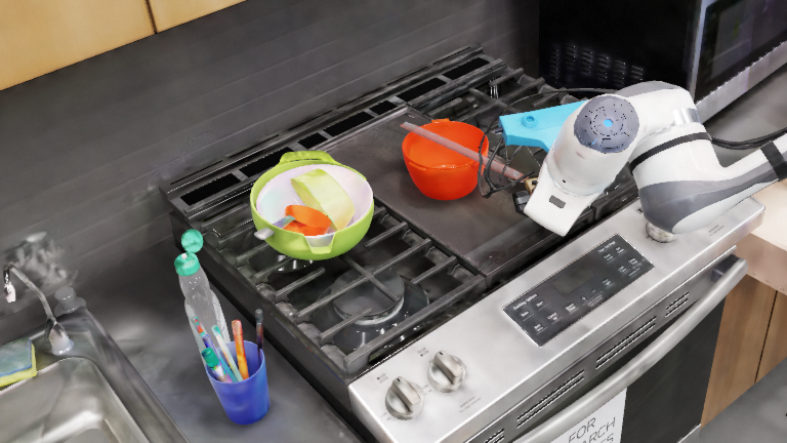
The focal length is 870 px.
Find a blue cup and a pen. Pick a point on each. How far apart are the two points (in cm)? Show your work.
Blue cup: at (251, 394), depth ≈ 117.5 cm
Pen: at (217, 333), depth ≈ 120.1 cm
Gap across the image ≈ 9.3 cm
Depth gap = 120.1 − 117.5 = 2.6 cm
Distance = √(gap across the image² + depth gap²) = √(9.3² + 2.6²) = 9.7 cm
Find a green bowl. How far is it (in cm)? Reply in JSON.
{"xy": [299, 246], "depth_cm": 125.0}
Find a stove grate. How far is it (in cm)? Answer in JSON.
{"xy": [305, 326], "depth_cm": 123.2}
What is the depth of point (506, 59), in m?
1.930
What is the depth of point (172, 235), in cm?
158.1
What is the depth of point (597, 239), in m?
1.347
